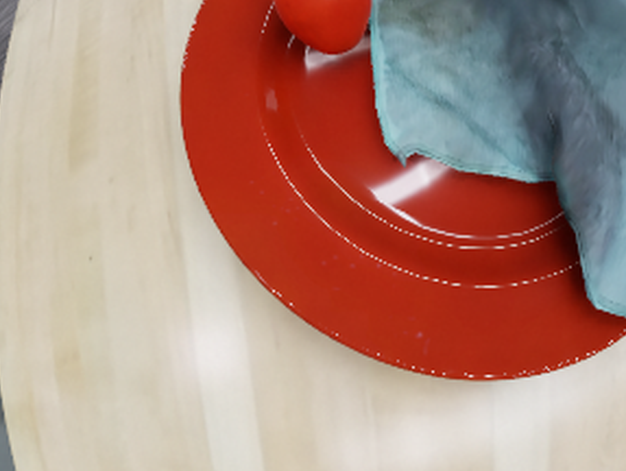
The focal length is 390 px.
1. The point at (153, 323) and the red toy seen at (328, 3): which of them is farther from the lens?
The point at (153, 323)
2. Based on this photo, what's the distance between the red toy seen at (328, 3) and the point at (153, 323)?
0.167 m
3. Distance, the point at (596, 201) to the point at (332, 243)?
0.104 m
4. Out of the point at (210, 153) and the point at (83, 77), which one is the farther away?
The point at (83, 77)
5. For this image, determine the depth of the point at (332, 243).
0.151 m
6. Answer this for the image: the point at (254, 92) closer to the camera than the point at (596, 201)? Return a boolean.
False
